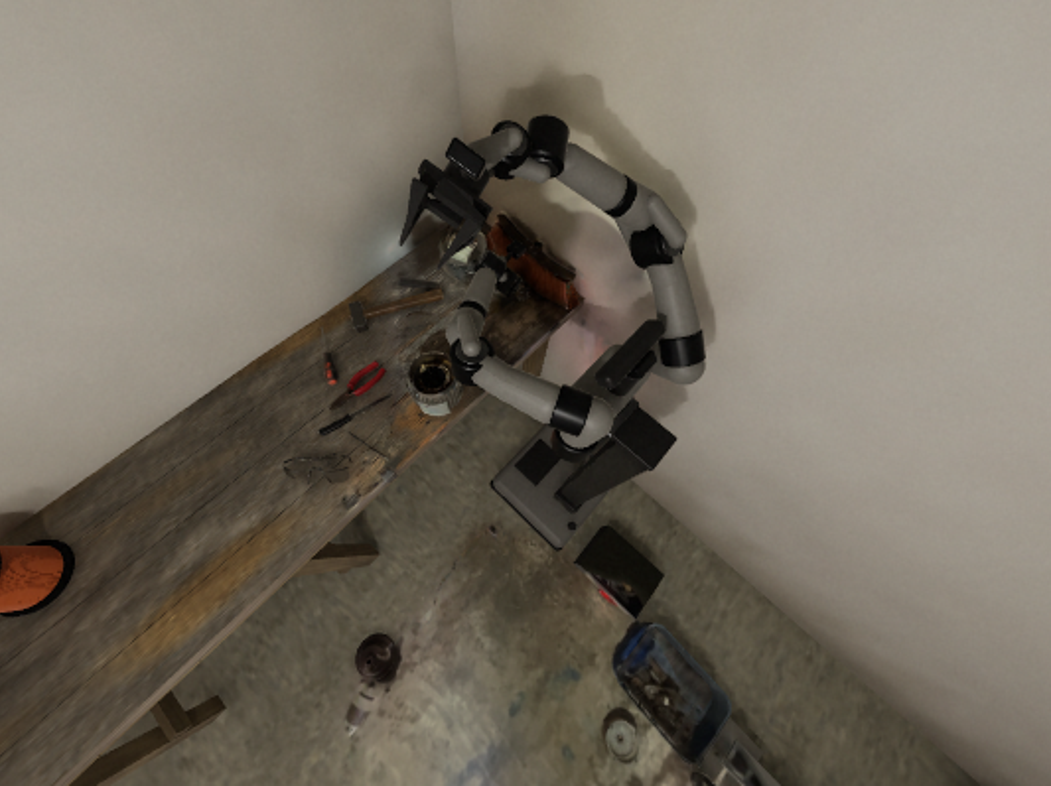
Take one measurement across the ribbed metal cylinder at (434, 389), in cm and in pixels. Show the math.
Real size: about 17.4 cm
Opposite edges: (420, 354), (445, 413)
Apparent size = sqrt((445 - 420)^2 + (413 - 354)^2) = 64 px
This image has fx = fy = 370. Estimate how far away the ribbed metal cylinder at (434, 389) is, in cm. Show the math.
Depth = focal length * real size / apparent size = 370 * 17.4 / 64 = 100.6 cm
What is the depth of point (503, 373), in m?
0.71
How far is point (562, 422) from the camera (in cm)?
68.2
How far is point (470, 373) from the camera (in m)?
0.72
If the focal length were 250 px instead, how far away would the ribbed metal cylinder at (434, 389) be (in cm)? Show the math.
Depth = focal length * real size / apparent size = 250 * 17.4 / 64 = 68.0 cm
